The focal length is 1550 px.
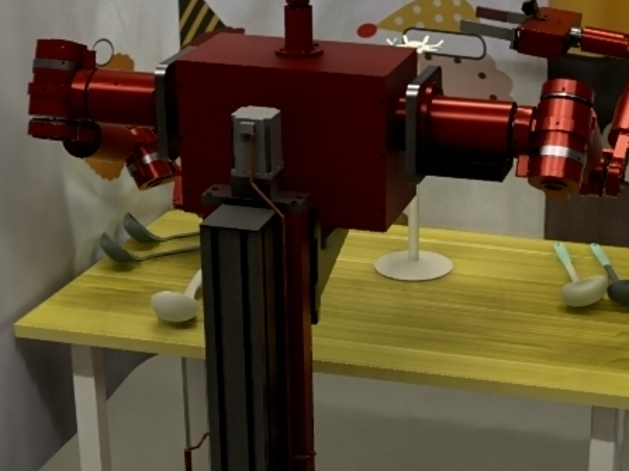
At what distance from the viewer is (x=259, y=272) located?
2028 millimetres

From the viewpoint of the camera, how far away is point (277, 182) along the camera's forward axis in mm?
2097

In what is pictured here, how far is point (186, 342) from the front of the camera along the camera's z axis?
2.534 metres

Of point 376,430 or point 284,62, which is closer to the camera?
point 284,62

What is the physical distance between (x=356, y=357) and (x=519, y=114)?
54.1 centimetres

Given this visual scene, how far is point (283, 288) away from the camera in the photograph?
2115 millimetres

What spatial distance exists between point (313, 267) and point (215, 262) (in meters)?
0.155

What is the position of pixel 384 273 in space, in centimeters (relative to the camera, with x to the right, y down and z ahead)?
(12.5, 6.8, 277.2)

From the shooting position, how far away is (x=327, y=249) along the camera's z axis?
221.3 cm

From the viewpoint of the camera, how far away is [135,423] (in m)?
3.864

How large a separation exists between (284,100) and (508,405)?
1.921 meters

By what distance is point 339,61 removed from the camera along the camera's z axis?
2.172m

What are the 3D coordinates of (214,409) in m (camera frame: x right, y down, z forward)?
(-0.134, 0.236, 2.122)

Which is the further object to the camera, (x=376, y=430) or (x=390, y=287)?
(x=376, y=430)

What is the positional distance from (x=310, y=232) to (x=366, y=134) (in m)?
0.156

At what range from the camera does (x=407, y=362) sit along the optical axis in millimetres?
2443

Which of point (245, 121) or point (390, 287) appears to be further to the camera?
point (390, 287)
